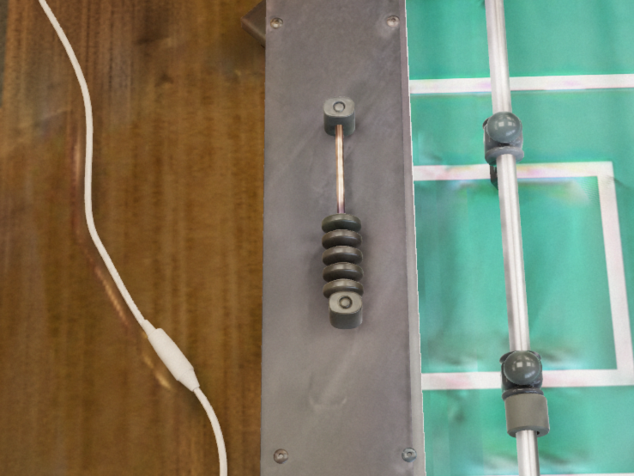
- Compare the depth of the goalie rod @ (498, 155) and point (230, 390). Which is farther?
- Point (230, 390).
- Give me the direct distance from the score bead @ (333, 285) to the goalie rod @ (498, 155). Answer in m.
- Approx. 0.21 metres.
- Quick one: the score bead @ (333, 285) or point (198, 326), which is farther out from the camera?
- Point (198, 326).
- Quick one: depth of point (469, 301)? Answer in m.
- Approx. 1.24 metres.
- Check whether the distance from the camera to point (431, 173) is below 3 metres. Yes or no?
- Yes.
- Judging from the image, how far is point (431, 173) from point (463, 250)? Answer in m.
- Approx. 0.08 metres.
- Point (544, 67) and point (136, 141): which of them is farther from the lens?
- Point (136, 141).
